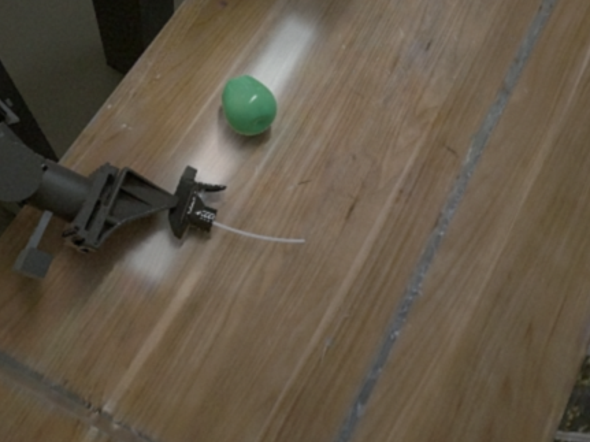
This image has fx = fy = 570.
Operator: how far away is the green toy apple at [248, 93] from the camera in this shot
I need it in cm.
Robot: 71.5
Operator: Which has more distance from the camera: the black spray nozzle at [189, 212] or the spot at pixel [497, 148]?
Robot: spot at pixel [497, 148]
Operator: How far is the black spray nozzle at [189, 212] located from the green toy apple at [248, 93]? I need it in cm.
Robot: 16.6
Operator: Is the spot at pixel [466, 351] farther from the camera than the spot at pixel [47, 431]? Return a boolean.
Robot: True
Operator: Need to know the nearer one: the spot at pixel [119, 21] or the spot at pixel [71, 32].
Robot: spot at pixel [119, 21]
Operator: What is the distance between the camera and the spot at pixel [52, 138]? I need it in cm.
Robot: 159.3
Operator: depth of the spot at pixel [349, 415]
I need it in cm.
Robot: 71.8
